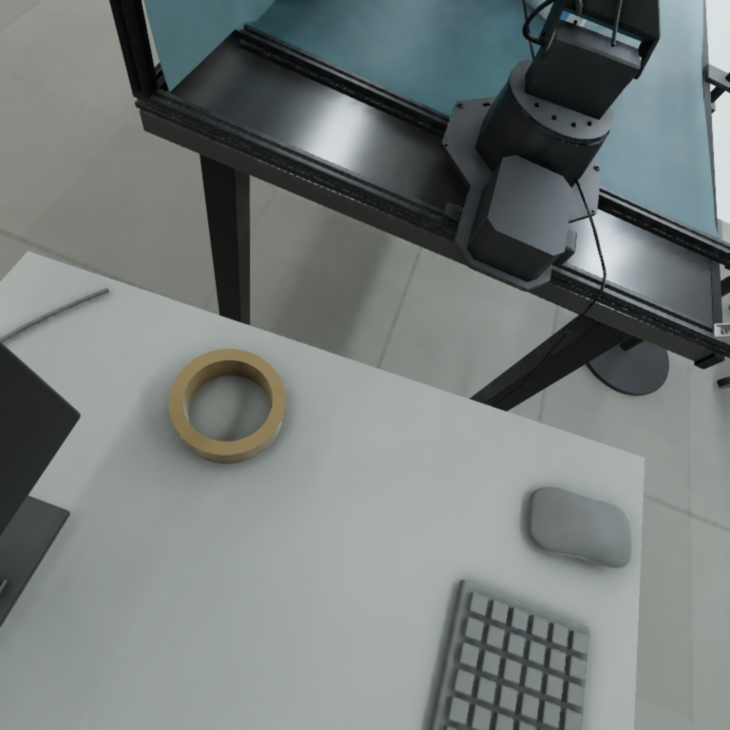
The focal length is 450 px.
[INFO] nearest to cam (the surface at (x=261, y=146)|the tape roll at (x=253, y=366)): The tape roll at (x=253, y=366)
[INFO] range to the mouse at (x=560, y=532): 0.414 meters
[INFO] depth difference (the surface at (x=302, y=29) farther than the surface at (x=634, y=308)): 0.087 meters
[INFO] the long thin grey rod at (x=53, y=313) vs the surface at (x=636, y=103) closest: The long thin grey rod at (x=53, y=313)
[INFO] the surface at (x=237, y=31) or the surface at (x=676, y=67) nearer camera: The surface at (x=237, y=31)
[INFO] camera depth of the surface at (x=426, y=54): 0.664 meters
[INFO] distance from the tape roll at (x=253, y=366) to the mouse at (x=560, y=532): 0.316 meters
